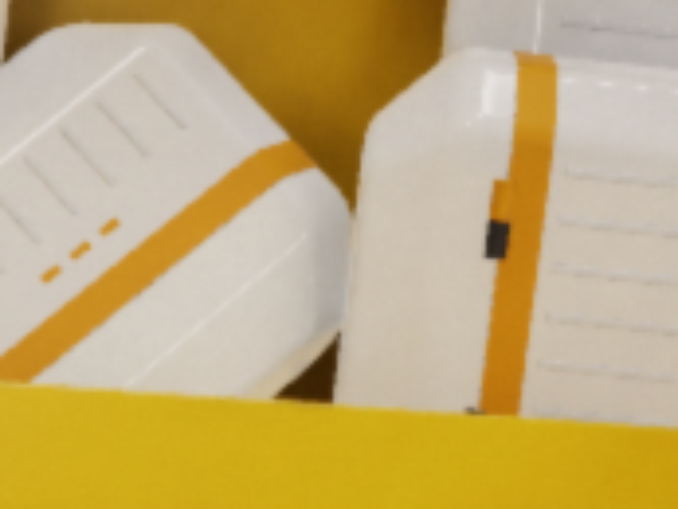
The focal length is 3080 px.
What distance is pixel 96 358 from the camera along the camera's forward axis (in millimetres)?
301

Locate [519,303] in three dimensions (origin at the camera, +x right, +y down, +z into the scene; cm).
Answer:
(1.7, 0.5, 29.7)

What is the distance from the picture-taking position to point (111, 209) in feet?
1.01

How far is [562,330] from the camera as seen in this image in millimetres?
298

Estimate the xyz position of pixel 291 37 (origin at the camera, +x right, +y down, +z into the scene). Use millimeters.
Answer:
(-5, -24, 336)

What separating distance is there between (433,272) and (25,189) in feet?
0.14

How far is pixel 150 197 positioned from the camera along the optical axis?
12.09 inches

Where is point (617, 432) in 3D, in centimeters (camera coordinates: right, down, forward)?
(2.2, 1.4, 24.7)

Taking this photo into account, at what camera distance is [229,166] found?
1.013 ft

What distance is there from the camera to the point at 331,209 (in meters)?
0.31

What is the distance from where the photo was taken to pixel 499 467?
245 millimetres

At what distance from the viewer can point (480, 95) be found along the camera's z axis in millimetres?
295

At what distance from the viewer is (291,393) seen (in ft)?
1.06
